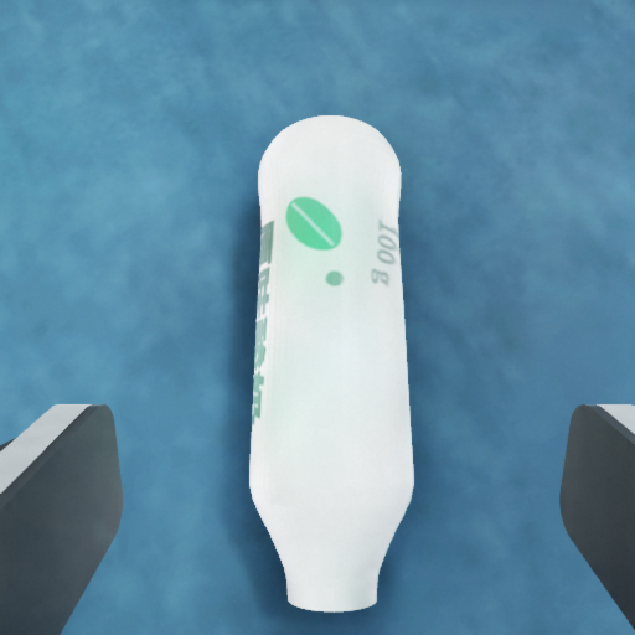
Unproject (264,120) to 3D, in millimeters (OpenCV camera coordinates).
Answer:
(-18, -67, 176)

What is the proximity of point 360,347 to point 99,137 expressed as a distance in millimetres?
121

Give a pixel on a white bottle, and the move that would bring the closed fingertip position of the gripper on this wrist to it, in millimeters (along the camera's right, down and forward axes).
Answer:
(313, 444), offset (-5, 5, 29)

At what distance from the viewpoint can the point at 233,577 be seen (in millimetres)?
141

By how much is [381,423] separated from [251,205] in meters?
0.088

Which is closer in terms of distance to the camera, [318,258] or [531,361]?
[318,258]

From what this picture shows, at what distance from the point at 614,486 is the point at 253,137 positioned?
14.8 centimetres

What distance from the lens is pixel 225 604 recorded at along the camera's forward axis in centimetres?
13.9

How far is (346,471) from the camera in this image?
0.357 feet

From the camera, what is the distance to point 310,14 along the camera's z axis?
18.7 centimetres

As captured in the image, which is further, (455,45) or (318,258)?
(455,45)

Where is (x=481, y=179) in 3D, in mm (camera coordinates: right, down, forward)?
(54, -45, 170)

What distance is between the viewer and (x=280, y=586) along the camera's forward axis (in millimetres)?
140

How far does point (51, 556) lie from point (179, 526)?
8.8 centimetres

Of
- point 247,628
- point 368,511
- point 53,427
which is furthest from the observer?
point 247,628

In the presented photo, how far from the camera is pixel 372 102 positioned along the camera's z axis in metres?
0.178

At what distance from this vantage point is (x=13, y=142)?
0.173 m

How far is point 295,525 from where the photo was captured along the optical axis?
0.364 ft
